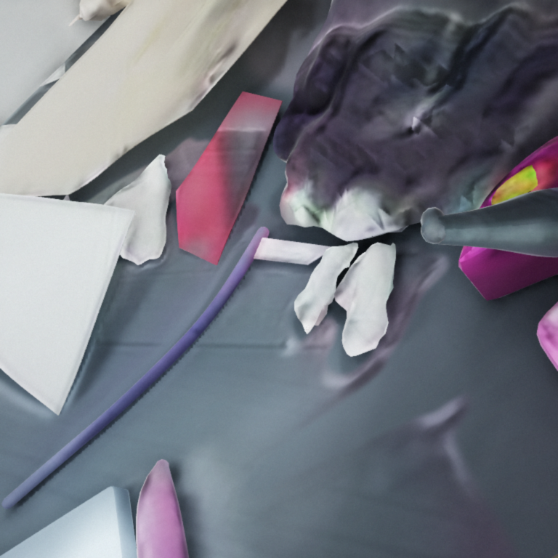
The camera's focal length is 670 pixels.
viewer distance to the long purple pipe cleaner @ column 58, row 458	31.5 cm
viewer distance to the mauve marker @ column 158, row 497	25.9 cm
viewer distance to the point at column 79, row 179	40.8 cm
